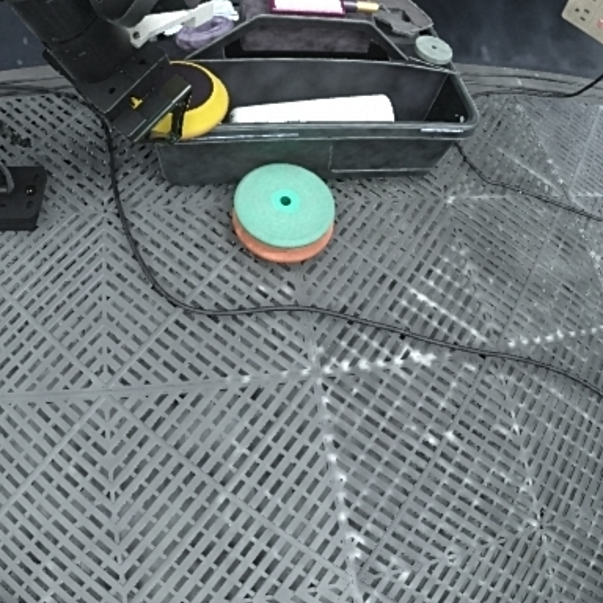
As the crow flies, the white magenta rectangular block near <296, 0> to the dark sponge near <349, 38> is 7.7 centimeters.
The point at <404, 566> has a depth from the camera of 43.8 centimeters.
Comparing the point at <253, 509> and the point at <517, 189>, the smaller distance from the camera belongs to the point at <253, 509>.
